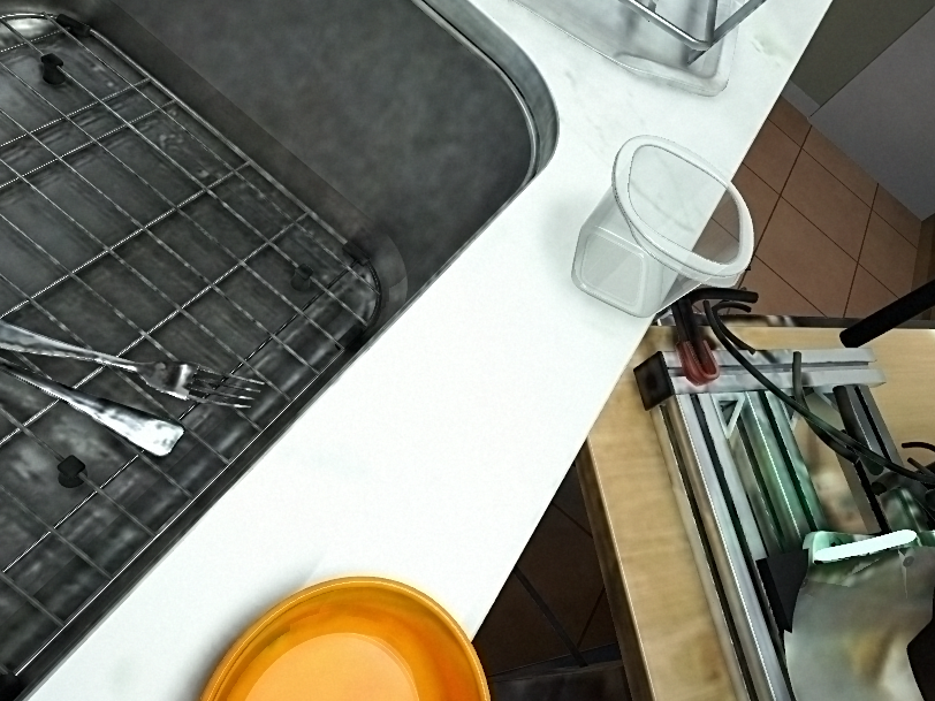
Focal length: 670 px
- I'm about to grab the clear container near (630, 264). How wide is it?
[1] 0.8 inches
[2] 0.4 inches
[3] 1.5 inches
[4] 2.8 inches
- 4
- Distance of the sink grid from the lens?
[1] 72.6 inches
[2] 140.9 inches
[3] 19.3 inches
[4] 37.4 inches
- 3
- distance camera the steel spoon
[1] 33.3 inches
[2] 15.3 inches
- 2
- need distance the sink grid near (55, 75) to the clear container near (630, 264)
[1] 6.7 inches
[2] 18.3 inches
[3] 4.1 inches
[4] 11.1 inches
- 2
